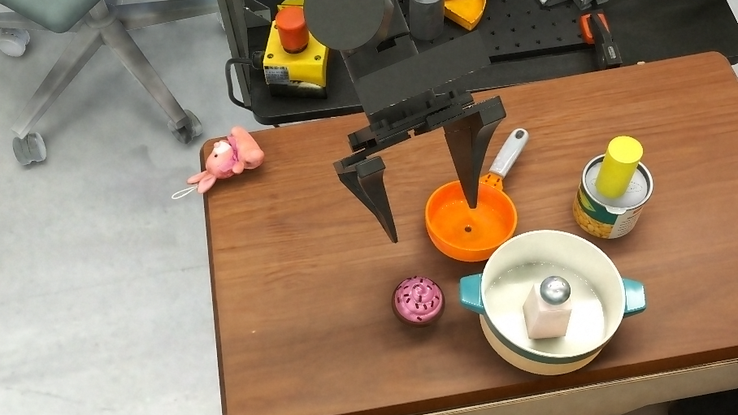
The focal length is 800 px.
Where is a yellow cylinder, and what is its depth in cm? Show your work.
Position in the image: (610, 170)
Endpoints: (603, 160), (633, 173)
Size in pixels = sqrt((633 - 603)**2 + (173 - 160)**2) = 33 px
True size ~ 2.9 cm
Depth = focal length * true size / size in pixels = 800 * 2.9 / 33 = 70.3 cm
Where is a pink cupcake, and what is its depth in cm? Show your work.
Position in the image: (417, 307)
Endpoints: (399, 283), (437, 321)
Size in pixels = sqrt((437 - 399)**2 + (321 - 283)**2) = 54 px
True size ~ 5.0 cm
Depth = focal length * true size / size in pixels = 800 * 5.0 / 54 = 74.1 cm
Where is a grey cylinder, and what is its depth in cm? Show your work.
Position in the image: (422, 24)
Endpoints: (409, 9), (444, 9)
Size in pixels = 444 - 409 = 35 px
True size ~ 4.2 cm
Depth = focal length * true size / size in pixels = 800 * 4.2 / 35 = 96.0 cm
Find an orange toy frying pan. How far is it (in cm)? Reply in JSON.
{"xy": [450, 224], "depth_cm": 81.4}
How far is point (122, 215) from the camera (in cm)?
176.7
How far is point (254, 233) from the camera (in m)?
0.838
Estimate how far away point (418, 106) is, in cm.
61.2
